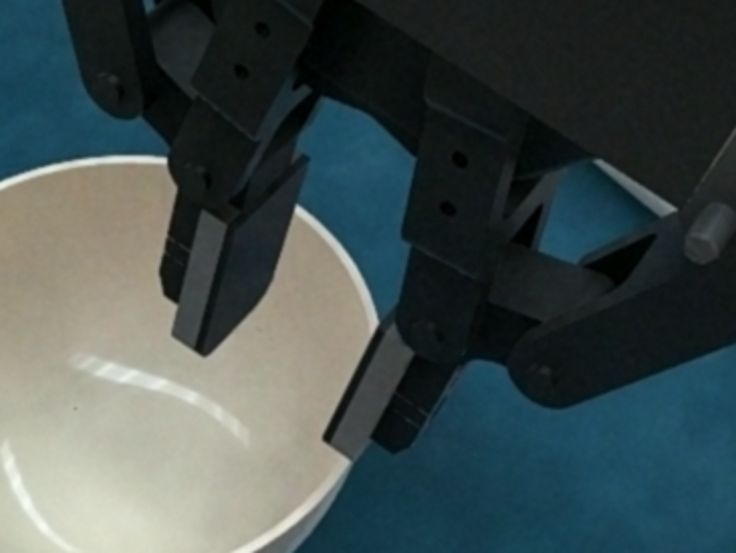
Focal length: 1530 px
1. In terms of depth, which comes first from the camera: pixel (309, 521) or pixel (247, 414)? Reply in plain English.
Pixel (309, 521) sits closer.
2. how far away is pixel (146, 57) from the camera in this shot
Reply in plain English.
Roughly 0.231m from the viewpoint.
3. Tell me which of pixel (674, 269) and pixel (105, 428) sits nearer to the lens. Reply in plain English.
Pixel (674, 269) is the nearer one.
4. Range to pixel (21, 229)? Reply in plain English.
Close to 0.383m.
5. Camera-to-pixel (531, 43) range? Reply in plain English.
Somewhere near 0.104m.
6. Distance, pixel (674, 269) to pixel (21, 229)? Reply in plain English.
Best guess: 0.223m.
